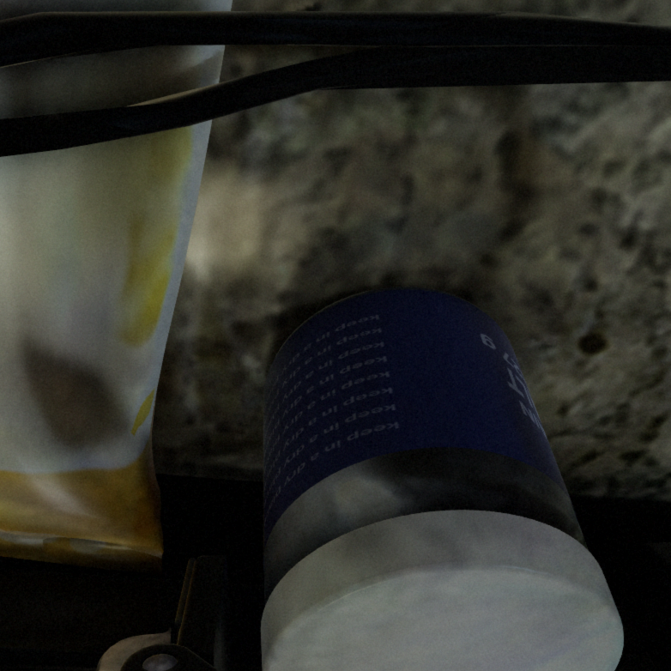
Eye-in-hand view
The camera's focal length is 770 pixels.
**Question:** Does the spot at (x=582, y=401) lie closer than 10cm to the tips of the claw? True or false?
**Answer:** true

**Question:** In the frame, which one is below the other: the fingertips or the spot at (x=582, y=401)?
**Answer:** the fingertips

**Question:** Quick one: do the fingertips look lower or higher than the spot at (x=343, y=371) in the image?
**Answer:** lower

